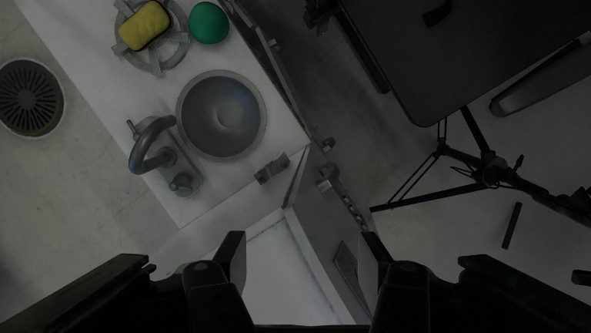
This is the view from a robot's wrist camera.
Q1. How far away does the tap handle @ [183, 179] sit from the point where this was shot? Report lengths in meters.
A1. about 0.686 meters

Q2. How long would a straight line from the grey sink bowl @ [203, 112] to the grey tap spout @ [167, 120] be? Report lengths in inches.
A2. about 6.7 inches

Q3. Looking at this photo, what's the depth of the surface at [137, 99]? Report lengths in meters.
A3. about 0.706 meters

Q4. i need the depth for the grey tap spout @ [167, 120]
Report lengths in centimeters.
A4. about 58.4 centimeters

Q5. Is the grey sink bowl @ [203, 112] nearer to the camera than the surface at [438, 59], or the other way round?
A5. the surface at [438, 59]

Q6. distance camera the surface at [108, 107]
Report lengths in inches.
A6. about 28.1 inches

